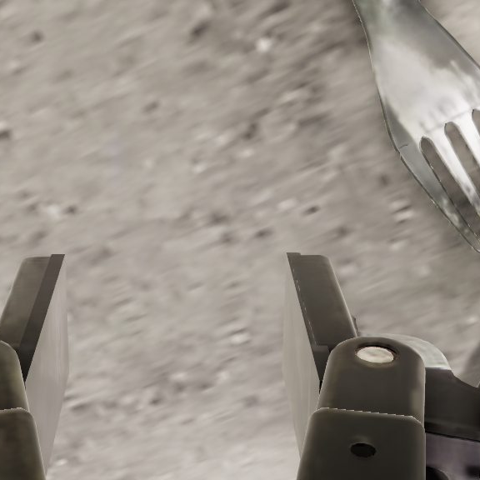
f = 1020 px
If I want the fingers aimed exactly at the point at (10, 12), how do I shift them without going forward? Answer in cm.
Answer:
Move 3.6 cm to the left and 4.1 cm up to align with the point at (10, 12).
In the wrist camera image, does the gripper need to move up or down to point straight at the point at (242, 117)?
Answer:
It's up.
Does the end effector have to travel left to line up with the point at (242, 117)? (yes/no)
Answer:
No.
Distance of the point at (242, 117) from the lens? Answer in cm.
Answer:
23.6 cm, roughly.
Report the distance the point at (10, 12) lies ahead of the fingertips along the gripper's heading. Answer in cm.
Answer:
The point at (10, 12) is 6.7 cm ahead.
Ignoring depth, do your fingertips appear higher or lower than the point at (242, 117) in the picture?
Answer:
The fingertips are lower in the picture.
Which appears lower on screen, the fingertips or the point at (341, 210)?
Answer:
In the shot, the fingertips appear lower than the point at (341, 210).
